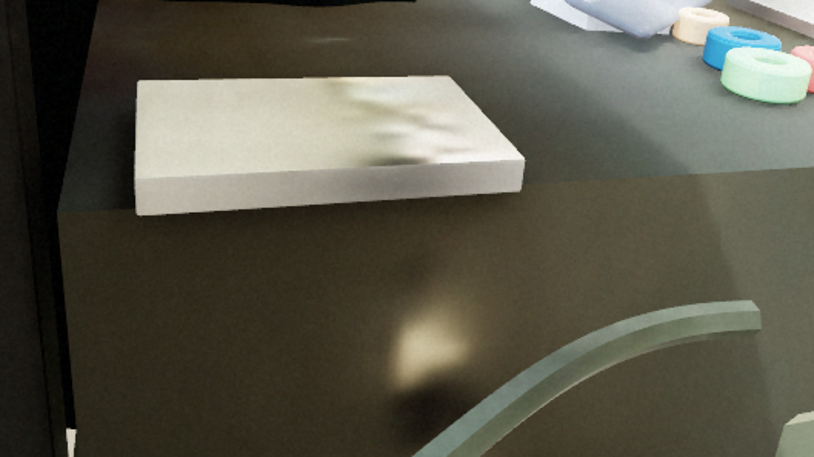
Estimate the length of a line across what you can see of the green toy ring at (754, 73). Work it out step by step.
True size ≈ 3.7 cm
Edges: (723, 67), (807, 84)
Size in pixels = √((807 − 723)² + (84 − 67)²) = 86 px
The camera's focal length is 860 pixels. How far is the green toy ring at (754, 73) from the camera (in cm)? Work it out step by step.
Depth = focal length × true size / size in pixels = 860 × 3.7 / 86 = 37.0 cm
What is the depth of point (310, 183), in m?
0.24
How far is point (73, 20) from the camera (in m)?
0.45
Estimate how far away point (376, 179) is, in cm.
25.1
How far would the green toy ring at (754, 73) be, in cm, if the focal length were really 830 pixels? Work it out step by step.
Depth = focal length × true size / size in pixels = 830 × 3.7 / 86 = 35.7 cm
